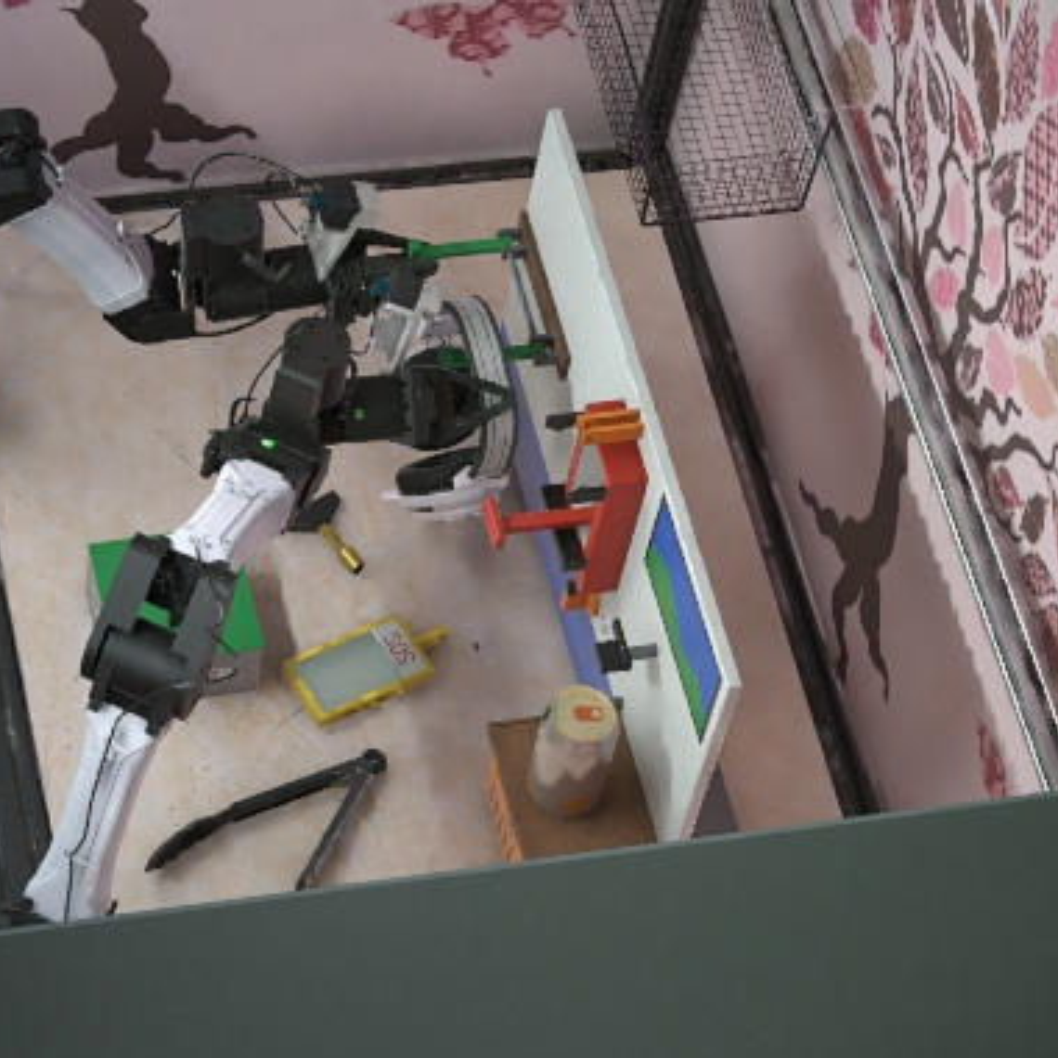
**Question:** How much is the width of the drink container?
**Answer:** 0.06 m.

